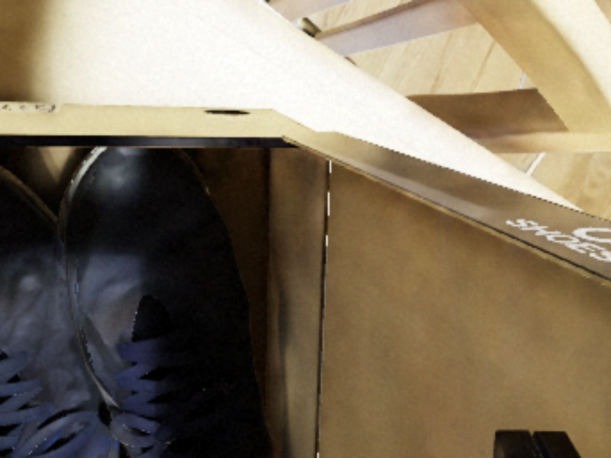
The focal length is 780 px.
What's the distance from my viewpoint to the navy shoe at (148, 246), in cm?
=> 40.9 centimeters.
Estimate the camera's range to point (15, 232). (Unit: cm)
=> 40.5 centimeters.
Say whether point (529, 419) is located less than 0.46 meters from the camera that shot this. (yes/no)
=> Yes.
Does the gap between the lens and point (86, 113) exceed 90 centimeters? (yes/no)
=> No.
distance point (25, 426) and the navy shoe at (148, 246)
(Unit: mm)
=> 111 millimeters.
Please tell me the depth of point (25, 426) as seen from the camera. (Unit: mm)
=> 406 millimeters.
